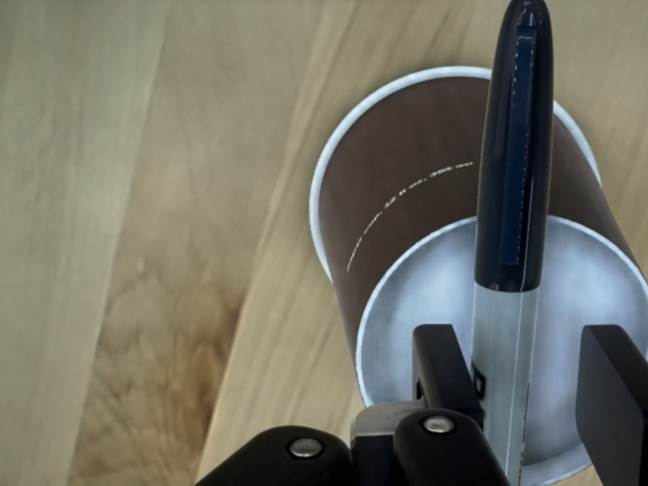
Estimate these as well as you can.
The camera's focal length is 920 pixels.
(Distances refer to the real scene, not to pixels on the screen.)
### Length of the straight line joining the spot at pixel (131, 44) and the spot at pixel (270, 247)?
3 inches.

### Length of the straight line joining the spot at pixel (156, 175) and the spot at pixel (480, 478)?
8 inches.

### Length of the straight line joining the spot at pixel (174, 114) and the spot at pixel (429, 356)?
6 inches.

### Checking: how far is the spot at pixel (270, 247) from my camera right now?
11 inches.

### Tell me which of the spot at pixel (26, 165) and the spot at pixel (429, 356) is more distant from the lens.
The spot at pixel (26, 165).

